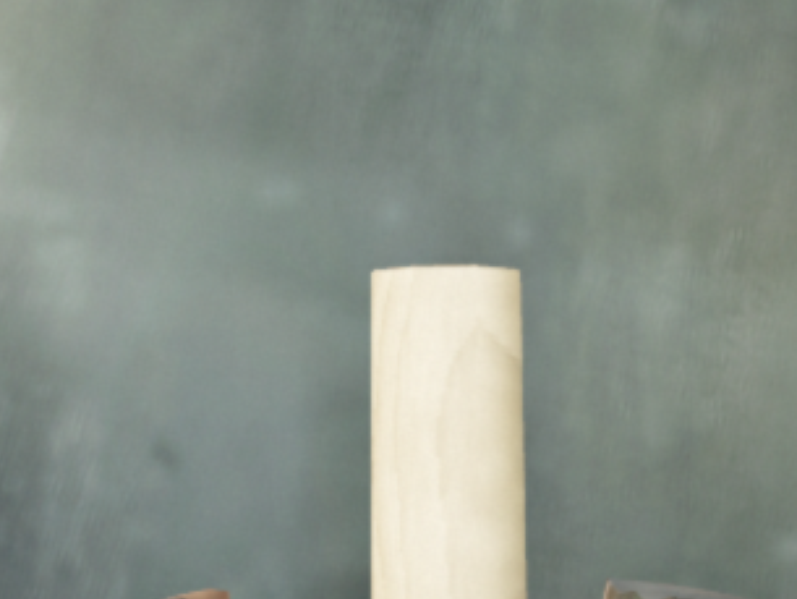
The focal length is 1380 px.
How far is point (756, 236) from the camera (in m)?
0.22
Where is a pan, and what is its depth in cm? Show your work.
Pixel: (461, 589)
Endpoints: (371, 487), (524, 487)
Size in the image = 524 - 371 = 153 px
Real size ~ 1.7 cm
Depth = focal length * real size / size in the image = 1380 * 1.7 / 153 = 15.3 cm
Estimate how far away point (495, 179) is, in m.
0.22
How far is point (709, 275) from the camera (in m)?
0.22
